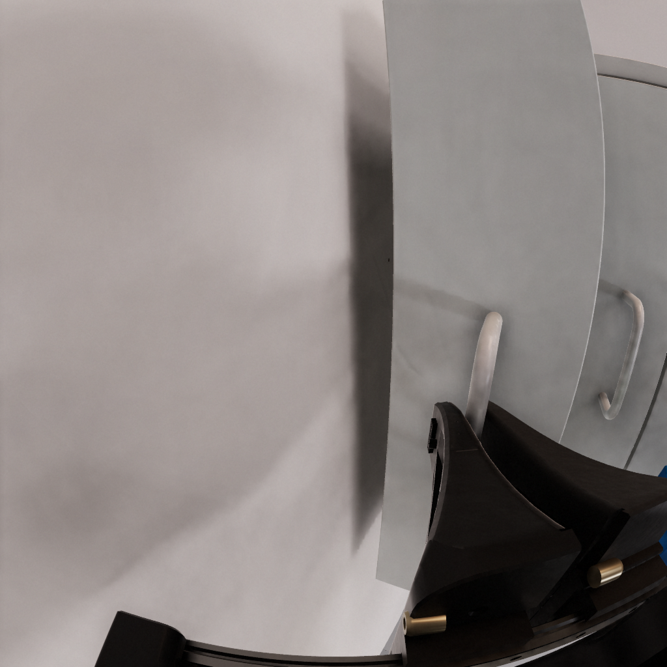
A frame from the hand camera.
Is the spot at pixel column 385, row 507 nearer to the point the photo was taken from than the spot at pixel column 148, row 376? (yes/no) No
Is the spot at pixel column 342, row 633 nearer to the point the photo was taken from than the spot at pixel column 626, row 79? (yes/no) No
Is the spot at pixel column 133, row 525 nearer to the point the photo was taken from than the spot at pixel column 561, row 236? (yes/no) Yes
Depth estimate for the spot at pixel column 178, row 439, please. A rough figure will do. About 0.07m
need distance the spot at pixel column 178, row 439 to the spot at pixel column 561, row 236
A rough figure will do. About 0.12m
Can you estimate how far the spot at pixel column 385, row 507 is from the spot at pixel column 626, row 79? A rough figure will do. About 0.27m
